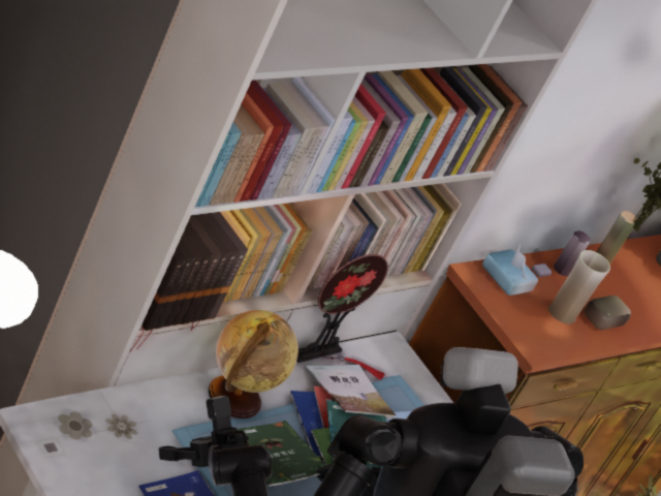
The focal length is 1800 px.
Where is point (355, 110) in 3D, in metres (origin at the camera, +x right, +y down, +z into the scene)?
(0.060, -0.325, 4.242)

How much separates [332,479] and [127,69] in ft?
3.649

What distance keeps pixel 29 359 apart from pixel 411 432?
1324 mm

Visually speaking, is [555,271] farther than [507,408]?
Yes

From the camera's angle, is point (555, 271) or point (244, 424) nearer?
point (244, 424)

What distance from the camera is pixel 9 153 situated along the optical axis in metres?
4.630

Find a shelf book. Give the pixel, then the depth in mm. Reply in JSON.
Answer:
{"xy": [405, 101], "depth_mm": 4339}

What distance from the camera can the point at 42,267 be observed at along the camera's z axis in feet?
14.990

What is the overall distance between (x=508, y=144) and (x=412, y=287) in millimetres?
510

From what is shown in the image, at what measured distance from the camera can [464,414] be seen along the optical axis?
3.809m

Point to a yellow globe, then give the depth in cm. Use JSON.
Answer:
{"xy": [251, 370], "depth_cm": 435.9}

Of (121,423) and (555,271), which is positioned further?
(555,271)

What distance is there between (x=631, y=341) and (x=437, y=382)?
557 mm

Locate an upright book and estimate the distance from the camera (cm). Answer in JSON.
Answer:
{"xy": [396, 200], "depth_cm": 472.2}

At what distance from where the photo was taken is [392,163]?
4.412m

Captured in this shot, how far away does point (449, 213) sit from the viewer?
481.2 centimetres

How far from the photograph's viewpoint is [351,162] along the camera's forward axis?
4310 mm

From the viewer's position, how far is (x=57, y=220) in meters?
4.491

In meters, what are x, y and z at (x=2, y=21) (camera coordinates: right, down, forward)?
(-0.835, -0.577, 4.583)

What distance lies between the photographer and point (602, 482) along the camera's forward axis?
5.564 meters
